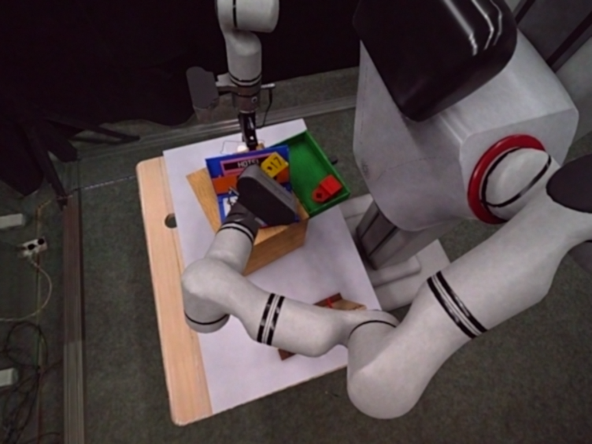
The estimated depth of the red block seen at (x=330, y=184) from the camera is 788 mm.
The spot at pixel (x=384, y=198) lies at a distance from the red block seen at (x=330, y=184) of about 250 mm.
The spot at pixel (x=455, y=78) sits 275 mm from the camera.
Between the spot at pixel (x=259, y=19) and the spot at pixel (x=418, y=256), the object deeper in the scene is the spot at pixel (x=418, y=256).
